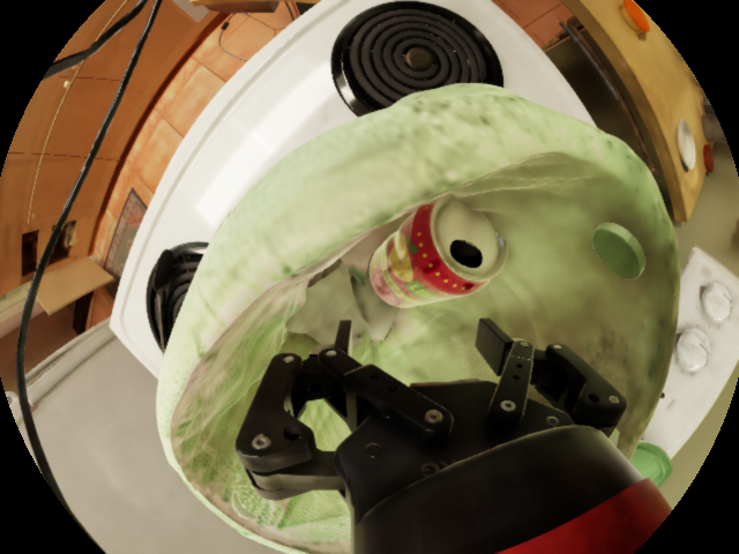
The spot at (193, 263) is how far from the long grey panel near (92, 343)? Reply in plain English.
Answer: From the long grey panel near (92, 343) to the spot at (193, 263) it is 52.2 centimeters.
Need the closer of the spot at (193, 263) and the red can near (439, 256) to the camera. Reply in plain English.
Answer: Of the red can near (439, 256) and the spot at (193, 263), the one nearer the lens is the red can near (439, 256).
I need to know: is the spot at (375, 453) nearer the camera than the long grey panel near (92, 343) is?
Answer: yes
